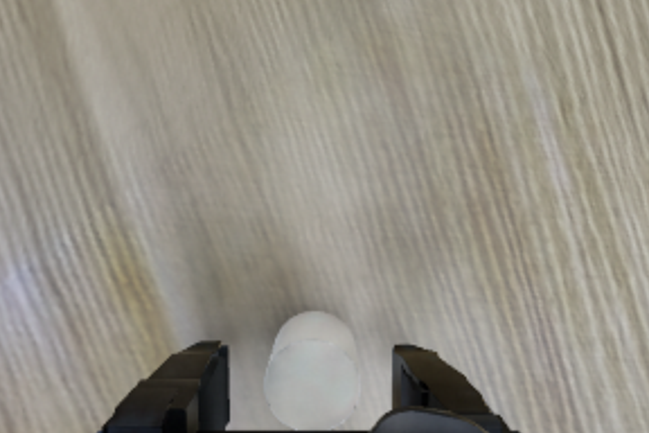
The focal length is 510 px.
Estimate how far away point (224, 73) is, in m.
0.172
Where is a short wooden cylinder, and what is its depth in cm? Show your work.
Location: (307, 398)
Endpoints: (265, 370), (359, 370)
Apparent size = 359 - 265 = 94 px
Real size: about 2.8 cm
Distance = focal length * real size / apparent size = 510 * 2.8 / 94 = 15.2 cm
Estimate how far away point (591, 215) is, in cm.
17.5
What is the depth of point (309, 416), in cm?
15.0
